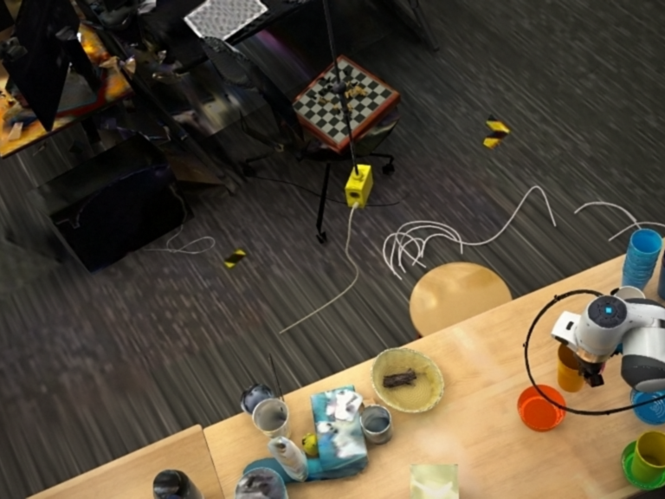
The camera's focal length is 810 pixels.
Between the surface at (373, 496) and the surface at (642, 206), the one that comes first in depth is the surface at (373, 496).
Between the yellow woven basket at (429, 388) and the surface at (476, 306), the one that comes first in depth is the yellow woven basket at (429, 388).
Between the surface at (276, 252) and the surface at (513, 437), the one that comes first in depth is the surface at (513, 437).
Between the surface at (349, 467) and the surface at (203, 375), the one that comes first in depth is the surface at (349, 467).
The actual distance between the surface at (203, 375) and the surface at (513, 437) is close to 1.64 metres.
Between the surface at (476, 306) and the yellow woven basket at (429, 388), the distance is 0.56 metres.
